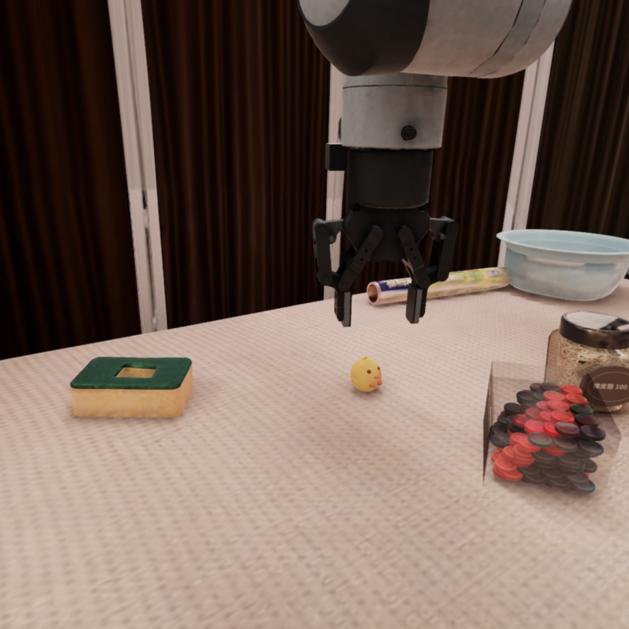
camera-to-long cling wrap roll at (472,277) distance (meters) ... 0.89
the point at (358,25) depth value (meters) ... 0.26
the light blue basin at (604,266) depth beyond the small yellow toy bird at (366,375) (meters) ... 0.31
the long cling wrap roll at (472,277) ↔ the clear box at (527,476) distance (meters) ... 0.57
